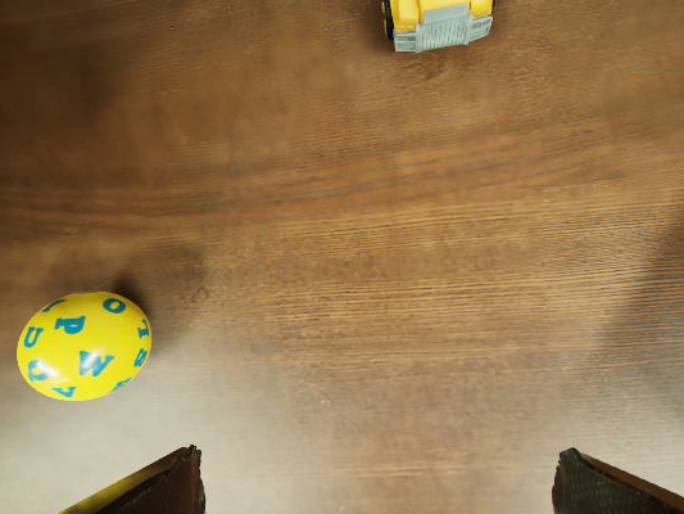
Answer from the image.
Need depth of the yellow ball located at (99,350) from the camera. 19.7 centimetres.
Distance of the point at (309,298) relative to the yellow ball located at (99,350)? 11.9 centimetres.
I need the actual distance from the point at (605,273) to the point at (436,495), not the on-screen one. 16.9 centimetres.
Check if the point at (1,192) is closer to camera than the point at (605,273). Nope.
